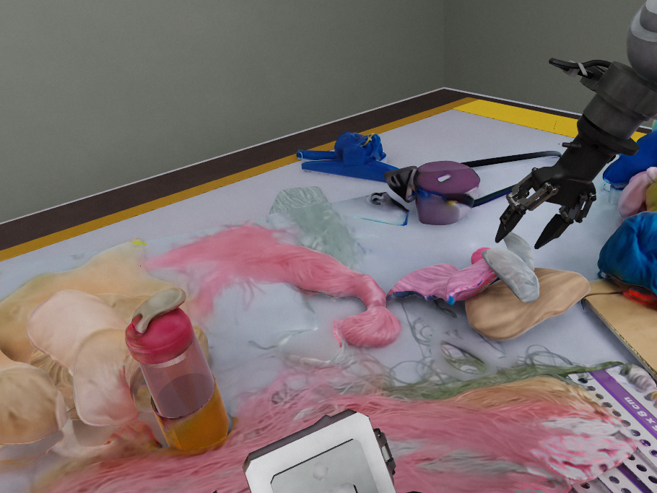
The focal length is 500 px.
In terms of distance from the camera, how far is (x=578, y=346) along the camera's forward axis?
646 millimetres

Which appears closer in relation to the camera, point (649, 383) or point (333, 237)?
point (649, 383)

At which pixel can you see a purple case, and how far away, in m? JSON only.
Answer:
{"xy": [453, 187], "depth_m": 0.968}

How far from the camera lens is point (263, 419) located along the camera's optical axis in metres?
0.603

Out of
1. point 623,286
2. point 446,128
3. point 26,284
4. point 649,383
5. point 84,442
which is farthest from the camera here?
point 446,128

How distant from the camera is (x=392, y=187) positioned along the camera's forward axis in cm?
99.4

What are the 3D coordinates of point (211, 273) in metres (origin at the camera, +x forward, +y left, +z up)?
(0.897, 0.208, -0.048)

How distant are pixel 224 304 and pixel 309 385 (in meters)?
0.242

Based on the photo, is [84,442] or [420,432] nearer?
[420,432]

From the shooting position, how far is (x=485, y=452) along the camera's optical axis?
485mm

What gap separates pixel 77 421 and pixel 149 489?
19.0 centimetres

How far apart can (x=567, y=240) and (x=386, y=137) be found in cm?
68.4

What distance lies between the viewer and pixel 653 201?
74.9cm

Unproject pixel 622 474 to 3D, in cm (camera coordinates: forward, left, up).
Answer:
(46.8, -28.1, -21.8)

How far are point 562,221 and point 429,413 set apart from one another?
33.5 cm

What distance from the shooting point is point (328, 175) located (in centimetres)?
123.0

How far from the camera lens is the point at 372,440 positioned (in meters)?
0.159

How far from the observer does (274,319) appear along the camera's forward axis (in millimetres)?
771
